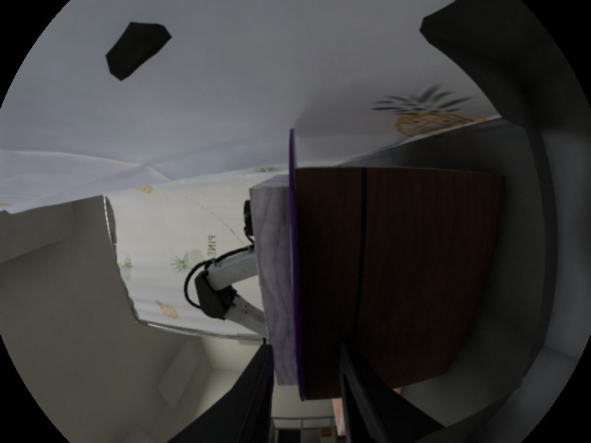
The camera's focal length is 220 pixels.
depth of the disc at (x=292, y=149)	8.8 cm
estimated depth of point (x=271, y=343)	10.9 cm
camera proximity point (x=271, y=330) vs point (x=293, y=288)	Point (x=293, y=288)
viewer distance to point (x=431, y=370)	10.3 cm
